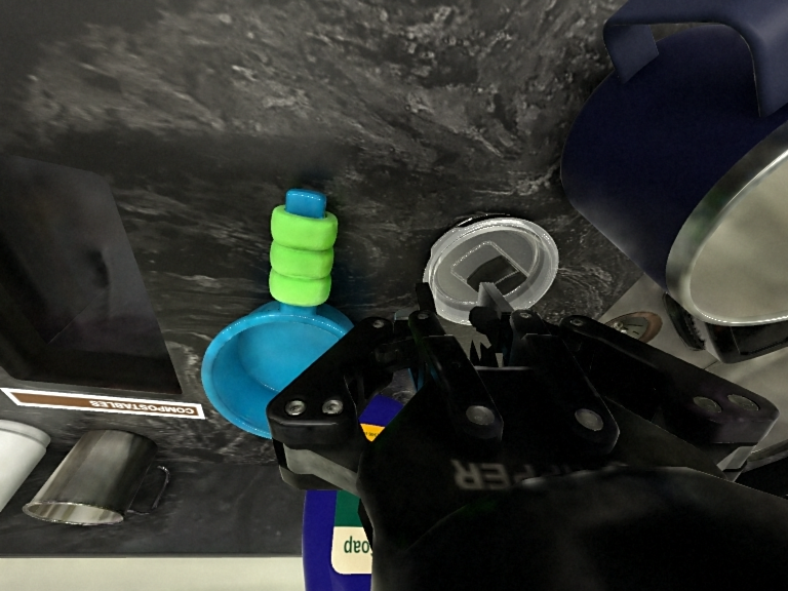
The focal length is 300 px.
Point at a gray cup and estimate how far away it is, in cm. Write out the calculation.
Position in the image: (110, 466)
Edges: (65, 457), (133, 513)
Apparent span = sqrt((133 - 65)^2 + (513 - 457)^2) = 88 px
Physical span: about 10.1 cm
Depth = focal length * physical span / apparent span = 300 * 10.1 / 88 = 34.4 cm
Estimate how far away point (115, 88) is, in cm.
14.3
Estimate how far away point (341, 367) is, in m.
0.095
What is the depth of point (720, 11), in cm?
7.3
